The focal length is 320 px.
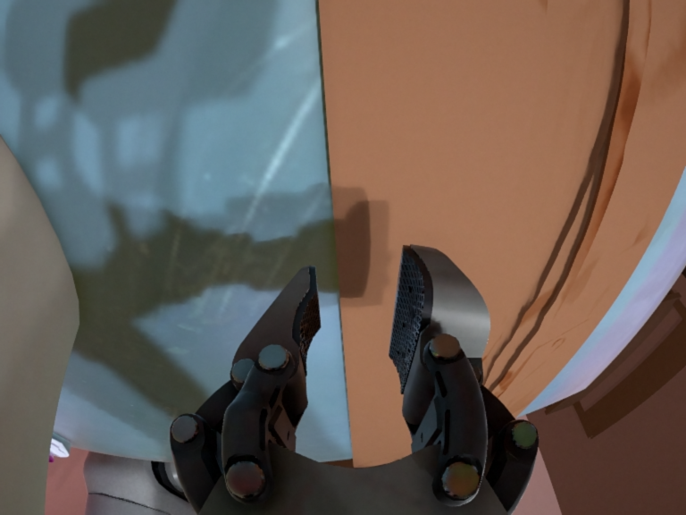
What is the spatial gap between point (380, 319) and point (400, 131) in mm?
104

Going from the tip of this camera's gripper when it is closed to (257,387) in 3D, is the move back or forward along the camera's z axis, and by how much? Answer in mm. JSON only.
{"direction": "back", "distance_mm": 58}

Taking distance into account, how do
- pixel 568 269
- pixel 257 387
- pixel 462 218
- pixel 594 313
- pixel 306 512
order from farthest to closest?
pixel 594 313 > pixel 568 269 > pixel 462 218 > pixel 257 387 > pixel 306 512

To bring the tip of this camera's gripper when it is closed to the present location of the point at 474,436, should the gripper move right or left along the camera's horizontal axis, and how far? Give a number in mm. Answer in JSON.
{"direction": "right", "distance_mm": 21}

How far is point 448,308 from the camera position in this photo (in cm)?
8.1

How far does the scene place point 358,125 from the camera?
0.104 meters

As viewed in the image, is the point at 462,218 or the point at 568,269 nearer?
the point at 462,218

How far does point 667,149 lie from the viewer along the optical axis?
0.385 feet

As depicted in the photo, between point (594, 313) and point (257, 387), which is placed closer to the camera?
point (257, 387)

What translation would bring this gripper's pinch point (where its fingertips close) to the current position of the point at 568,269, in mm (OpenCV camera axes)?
(134, 2, 37)

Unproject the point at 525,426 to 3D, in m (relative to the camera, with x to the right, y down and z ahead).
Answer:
(0.048, 0.045, 0.068)

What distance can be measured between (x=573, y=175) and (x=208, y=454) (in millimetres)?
179

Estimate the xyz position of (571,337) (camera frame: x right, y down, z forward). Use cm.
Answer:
(21.0, 7.4, 24.0)

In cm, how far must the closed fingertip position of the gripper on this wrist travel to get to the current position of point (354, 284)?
2.6

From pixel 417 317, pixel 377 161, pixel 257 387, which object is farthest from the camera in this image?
pixel 377 161

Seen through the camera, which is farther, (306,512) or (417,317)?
(417,317)

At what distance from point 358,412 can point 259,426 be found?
0.227 metres

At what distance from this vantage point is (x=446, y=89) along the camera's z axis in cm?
9.8

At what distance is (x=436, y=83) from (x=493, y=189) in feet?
0.179

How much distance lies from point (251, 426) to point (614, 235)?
0.736 ft

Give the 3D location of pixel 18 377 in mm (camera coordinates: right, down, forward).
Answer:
(-129, 48, 76)

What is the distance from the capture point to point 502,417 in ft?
0.250

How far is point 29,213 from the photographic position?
0.094 metres

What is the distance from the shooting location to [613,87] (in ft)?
0.302

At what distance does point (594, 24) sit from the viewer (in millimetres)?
76

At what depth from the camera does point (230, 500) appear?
5.2 centimetres

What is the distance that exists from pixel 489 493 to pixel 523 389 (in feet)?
1.054
